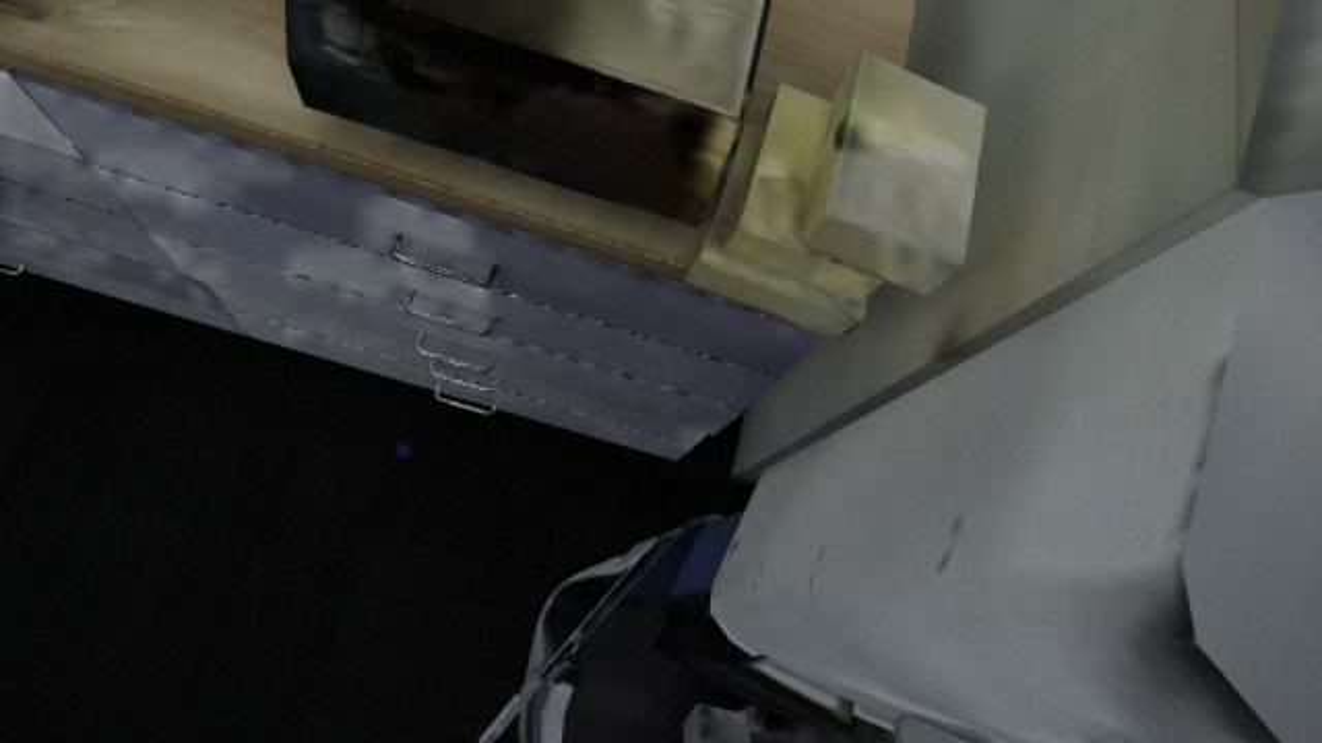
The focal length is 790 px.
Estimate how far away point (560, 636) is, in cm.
112.3
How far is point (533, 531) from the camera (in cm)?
145.6
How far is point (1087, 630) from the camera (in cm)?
23.9
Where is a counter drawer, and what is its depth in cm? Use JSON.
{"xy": [699, 312], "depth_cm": 79.1}
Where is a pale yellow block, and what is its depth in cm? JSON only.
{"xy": [775, 215], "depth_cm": 63.8}
